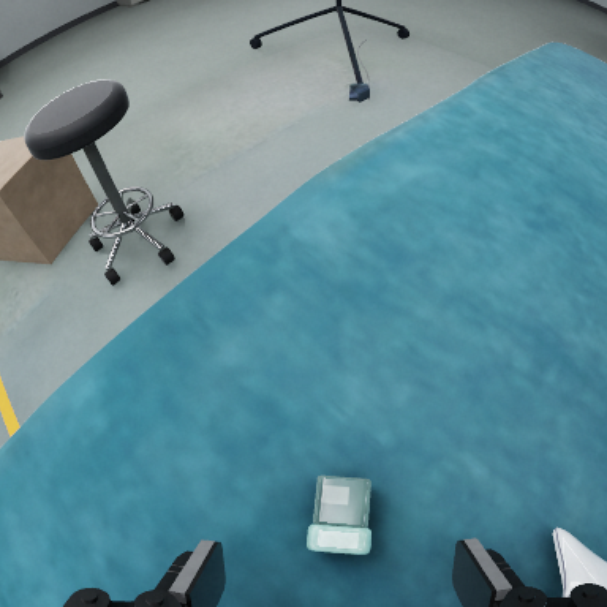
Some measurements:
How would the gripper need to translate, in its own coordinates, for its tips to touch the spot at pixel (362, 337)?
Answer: Right: 1 inch, up: 3 inches and forward: 3 inches.
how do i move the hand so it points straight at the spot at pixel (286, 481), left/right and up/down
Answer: Left: 1 inch and up: 1 inch.
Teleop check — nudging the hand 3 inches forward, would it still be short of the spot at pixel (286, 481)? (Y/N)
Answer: N.
